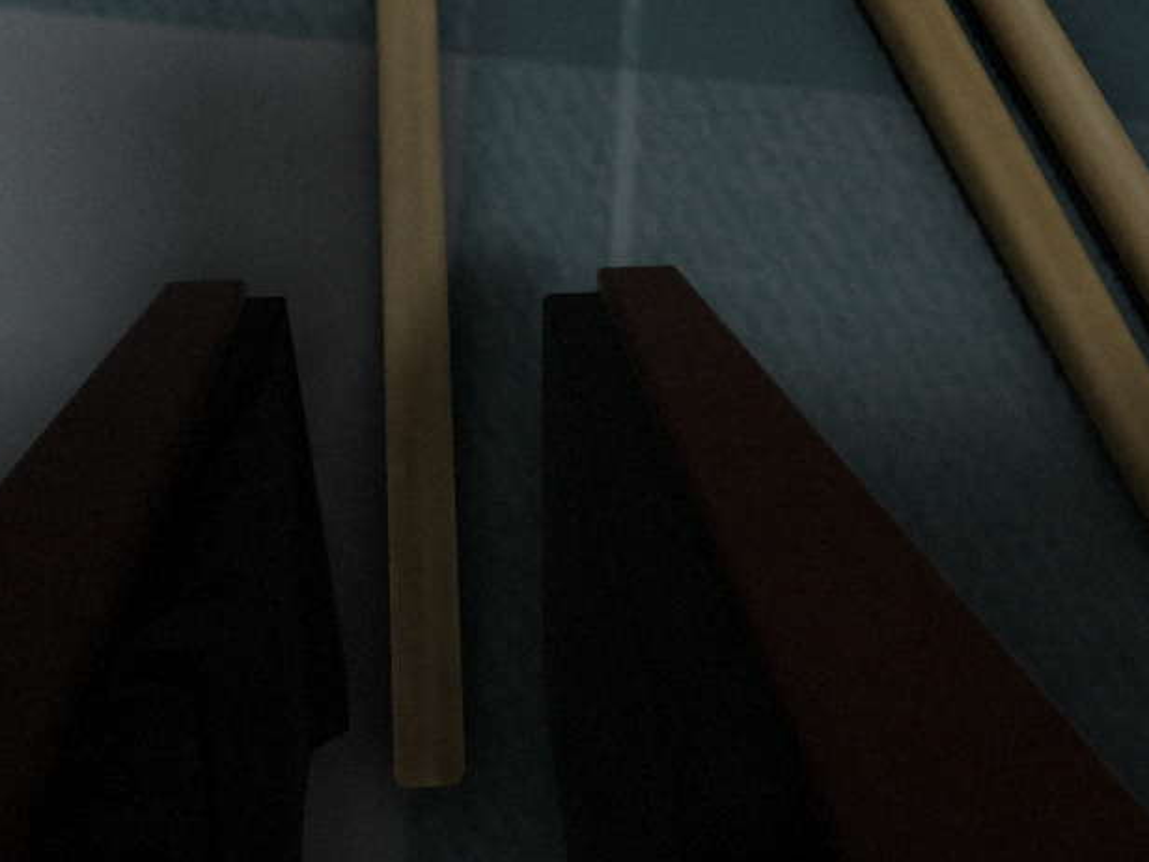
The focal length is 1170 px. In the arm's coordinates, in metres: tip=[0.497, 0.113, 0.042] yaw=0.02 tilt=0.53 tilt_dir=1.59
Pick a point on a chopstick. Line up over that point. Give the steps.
Chopstick: pixel (429, 390)
Going straight down, the gripper lands at: (432, 503)
Error right in the picture ≈ 0.000 m
Error up in the picture ≈ 0.009 m
Picture right, in the arm's axes = (cos(yaw), sin(yaw)) = (cos(0.02), sin(0.02)) = (1.000, 0.020)
Picture up, in the arm's axes = (-sin(yaw), cos(yaw)) = (-0.020, 1.000)
Move = error right · picture right + error up · picture up = 0.000 · (1.000, 0.020) + 0.009 · (-0.020, 1.000) = (0.000, 0.009) m
New position = tip + move = (0.497, 0.113) + (0.000, 0.009) = (0.497, 0.122) m
Length of the move = √(0.000² + 0.009²) = 0.009 m
Lined up before the move (within 0.02 m)? 0.009 < 0.02, so yes
